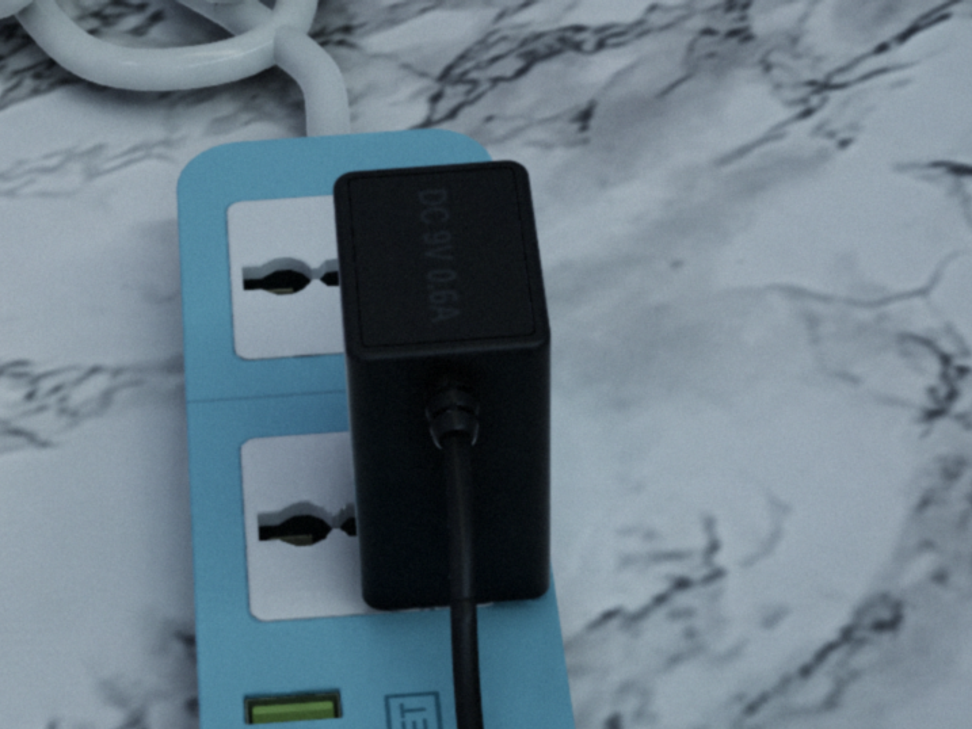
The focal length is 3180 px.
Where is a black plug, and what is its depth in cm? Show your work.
Location: (420, 263)
Opposite edges: (347, 391), (550, 377)
Size in pixels = √((550 - 347)² + (391 - 377)²) = 203 px
Real size ≈ 2.5 cm
Distance = focal length × real size / size in pixels = 3180 × 2.5 / 203 = 39.2 cm
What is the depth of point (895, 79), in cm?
54.4
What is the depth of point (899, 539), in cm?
47.4
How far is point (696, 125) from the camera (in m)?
0.538
